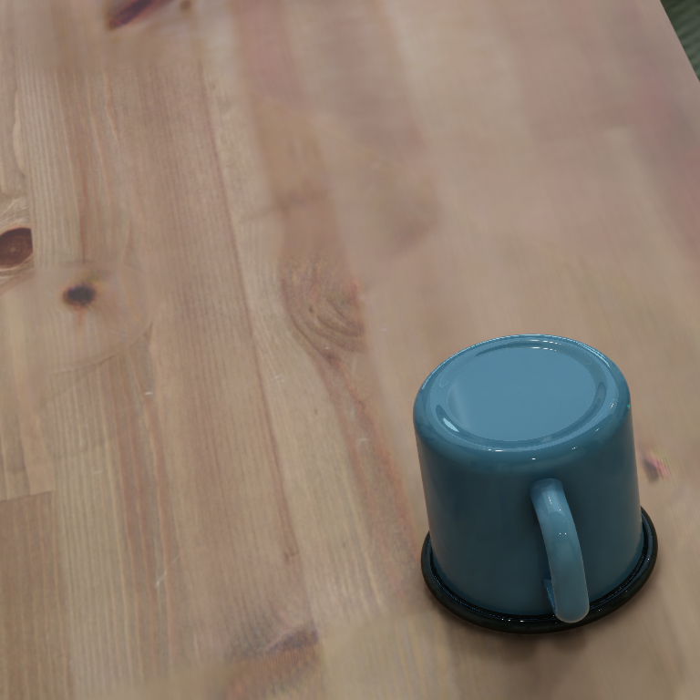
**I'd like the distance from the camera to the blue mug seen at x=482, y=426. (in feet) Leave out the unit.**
3.4

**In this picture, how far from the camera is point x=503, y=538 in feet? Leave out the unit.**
3.4

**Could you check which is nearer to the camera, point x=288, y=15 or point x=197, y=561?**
point x=197, y=561

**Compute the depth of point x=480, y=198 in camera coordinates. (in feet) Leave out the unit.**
4.3

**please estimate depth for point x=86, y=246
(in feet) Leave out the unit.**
4.3

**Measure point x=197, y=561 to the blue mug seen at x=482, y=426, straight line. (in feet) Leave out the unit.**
0.5

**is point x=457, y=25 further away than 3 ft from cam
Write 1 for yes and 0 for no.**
1

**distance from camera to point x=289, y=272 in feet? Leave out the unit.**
4.2

